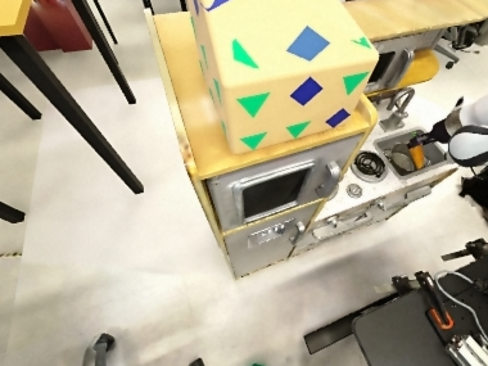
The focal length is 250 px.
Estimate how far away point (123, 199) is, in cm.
133.3
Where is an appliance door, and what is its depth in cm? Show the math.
Location: (287, 190)
Edge pixels: (214, 205), (345, 163)
Size in pixels = √((345 − 214)² + (205 − 163)²) = 138 px
Actual size ≈ 24.6 cm
Depth = focal length × actual size ÷ size in pixels = 250 × 24.6 ÷ 138 = 44.6 cm
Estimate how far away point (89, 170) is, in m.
1.407
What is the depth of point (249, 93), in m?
0.243
